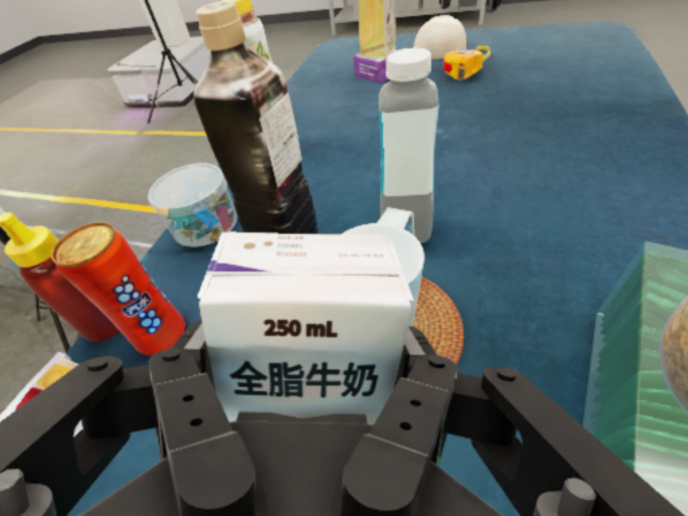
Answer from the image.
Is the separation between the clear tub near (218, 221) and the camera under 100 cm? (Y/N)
Y.

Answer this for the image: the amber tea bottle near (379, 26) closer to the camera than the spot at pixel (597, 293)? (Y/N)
N.

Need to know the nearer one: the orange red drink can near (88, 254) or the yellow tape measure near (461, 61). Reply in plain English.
Looking at the orange red drink can near (88, 254) and the yellow tape measure near (461, 61), the camera sits closer to the orange red drink can.

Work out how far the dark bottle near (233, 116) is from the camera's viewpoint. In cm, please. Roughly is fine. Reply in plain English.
The camera sees the dark bottle near (233, 116) at a depth of 30 cm.

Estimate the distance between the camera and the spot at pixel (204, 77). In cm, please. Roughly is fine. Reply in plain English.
In this image, the depth of the spot at pixel (204, 77) is roughly 30 cm.

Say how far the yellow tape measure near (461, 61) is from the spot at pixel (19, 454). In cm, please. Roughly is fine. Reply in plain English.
The distance separating the yellow tape measure near (461, 61) and the spot at pixel (19, 454) is roughly 82 cm.

